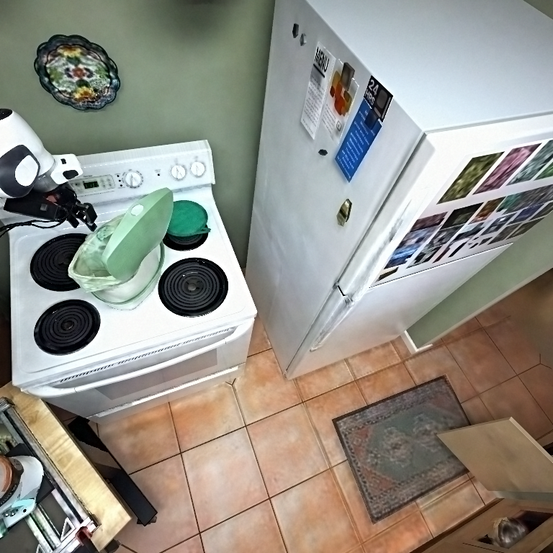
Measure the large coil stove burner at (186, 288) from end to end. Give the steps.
True span ≈ 18.8 cm
Opposite edges: (167, 297), (215, 275)
Apparent span = √((215 − 167)² + (297 − 275)²) = 53 px
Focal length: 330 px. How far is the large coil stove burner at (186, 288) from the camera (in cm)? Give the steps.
Distance from the camera = focal length × true span / apparent span = 330 × 18.8 / 53 = 117.1 cm
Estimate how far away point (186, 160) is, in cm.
122.4
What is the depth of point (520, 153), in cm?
68.6
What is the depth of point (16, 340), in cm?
102.3
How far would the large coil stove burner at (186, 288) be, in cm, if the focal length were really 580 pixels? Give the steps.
Distance from the camera = focal length × true span / apparent span = 580 × 18.8 / 53 = 205.7 cm
